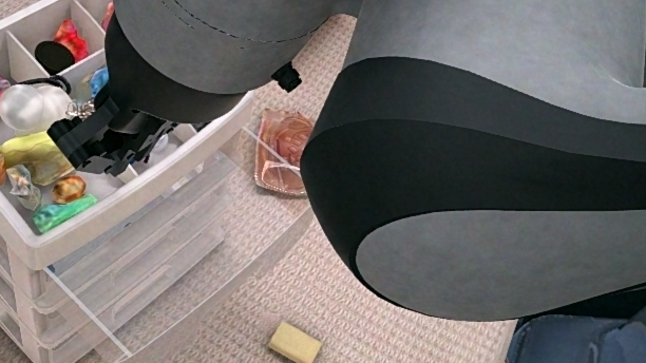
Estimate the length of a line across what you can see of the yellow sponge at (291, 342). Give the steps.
Real span ≈ 4.1 cm
Edges: (274, 333), (315, 356)
Span in the image = sqrt((315 - 274)^2 + (356 - 333)^2) = 47 px
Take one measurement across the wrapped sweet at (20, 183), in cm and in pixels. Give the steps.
Real span ≈ 3.2 cm
Edges: (10, 167), (35, 207)
Span in the image = sqrt((35 - 10)^2 + (207 - 167)^2) = 47 px
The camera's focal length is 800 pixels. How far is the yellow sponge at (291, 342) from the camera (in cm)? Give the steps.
Distance = focal length * real span / span in the image = 800 * 4.1 / 47 = 69.8 cm
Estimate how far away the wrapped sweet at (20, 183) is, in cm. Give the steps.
Distance = focal length * real span / span in the image = 800 * 3.2 / 47 = 54.5 cm
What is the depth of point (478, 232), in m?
0.21
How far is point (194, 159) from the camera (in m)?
0.59
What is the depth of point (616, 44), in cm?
23.0
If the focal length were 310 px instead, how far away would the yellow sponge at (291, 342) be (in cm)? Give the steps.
Distance = focal length * real span / span in the image = 310 * 4.1 / 47 = 27.0 cm
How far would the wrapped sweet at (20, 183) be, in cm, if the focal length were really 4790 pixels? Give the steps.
Distance = focal length * real span / span in the image = 4790 * 3.2 / 47 = 326.1 cm
